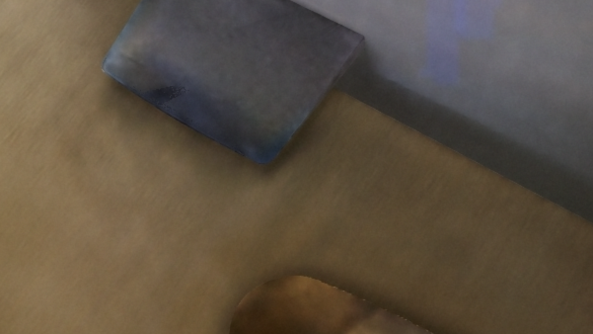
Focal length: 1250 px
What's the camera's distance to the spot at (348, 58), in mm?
I'd estimate 344 mm.

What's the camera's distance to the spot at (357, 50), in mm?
I'd estimate 346 mm.

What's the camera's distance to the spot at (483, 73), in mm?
I'd estimate 328 mm.

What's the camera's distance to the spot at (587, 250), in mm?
I'd estimate 322 mm.

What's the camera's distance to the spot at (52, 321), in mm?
I'd estimate 322 mm.

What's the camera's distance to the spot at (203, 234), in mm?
I'd estimate 330 mm.

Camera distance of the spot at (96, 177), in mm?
339 mm, roughly.

